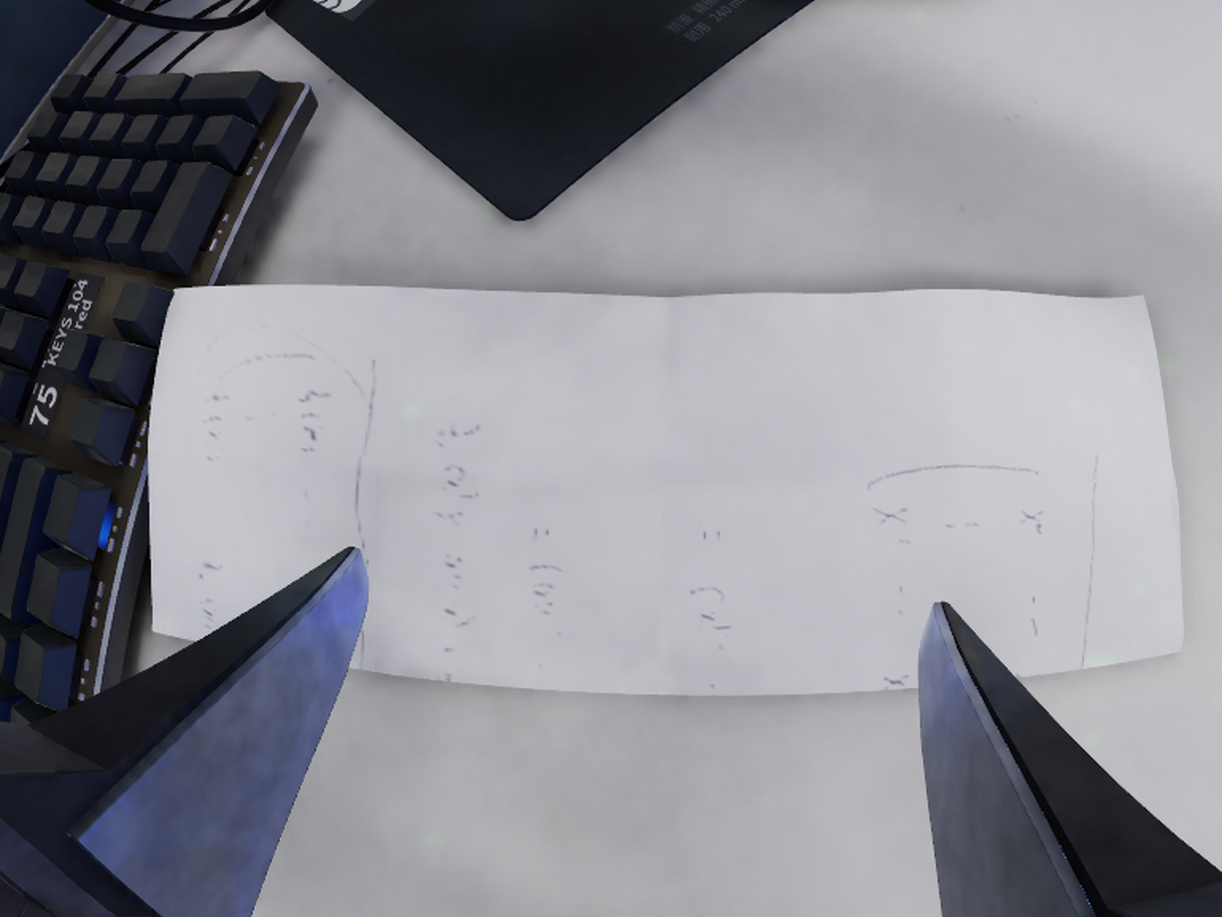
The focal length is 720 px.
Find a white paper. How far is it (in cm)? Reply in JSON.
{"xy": [784, 501], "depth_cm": 18.0}
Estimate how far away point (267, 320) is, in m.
0.177
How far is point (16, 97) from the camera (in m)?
0.244
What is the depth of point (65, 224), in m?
0.175
